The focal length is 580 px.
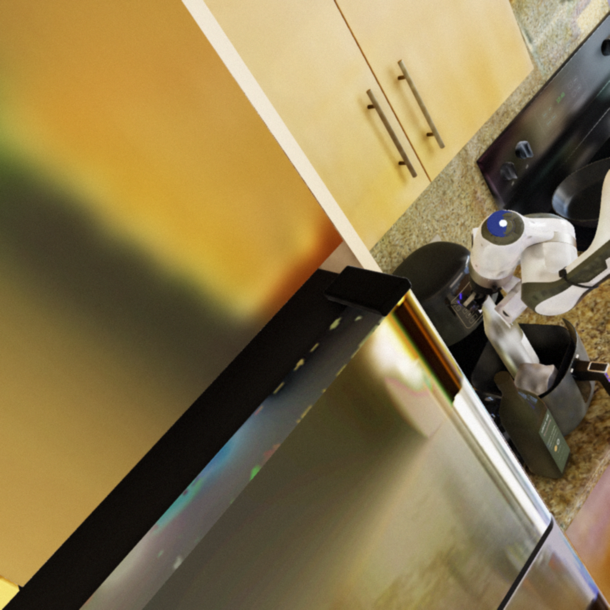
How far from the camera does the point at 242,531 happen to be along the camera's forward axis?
547mm

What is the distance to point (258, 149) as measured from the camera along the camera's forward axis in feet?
1.940

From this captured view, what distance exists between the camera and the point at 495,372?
4.837 ft

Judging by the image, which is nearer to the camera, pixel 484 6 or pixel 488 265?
pixel 488 265

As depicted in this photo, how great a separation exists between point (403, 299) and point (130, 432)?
1.009 feet

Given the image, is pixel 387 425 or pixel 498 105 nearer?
pixel 387 425

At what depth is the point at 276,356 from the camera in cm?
67.4

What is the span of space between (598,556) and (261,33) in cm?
134.6

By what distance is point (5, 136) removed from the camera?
1.532ft

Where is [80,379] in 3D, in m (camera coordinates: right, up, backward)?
(-0.207, -0.069, -0.536)

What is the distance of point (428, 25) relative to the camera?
3.785 feet

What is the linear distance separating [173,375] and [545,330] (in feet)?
3.528

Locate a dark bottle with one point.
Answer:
(531, 439)

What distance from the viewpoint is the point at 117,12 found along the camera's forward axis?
1.623 feet

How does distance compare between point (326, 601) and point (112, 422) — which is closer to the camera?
point (112, 422)

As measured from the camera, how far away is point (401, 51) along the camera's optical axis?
113.1 centimetres

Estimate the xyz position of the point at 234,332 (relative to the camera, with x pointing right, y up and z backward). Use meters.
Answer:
(-0.075, -0.029, -0.616)

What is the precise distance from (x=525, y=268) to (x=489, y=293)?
16.4cm
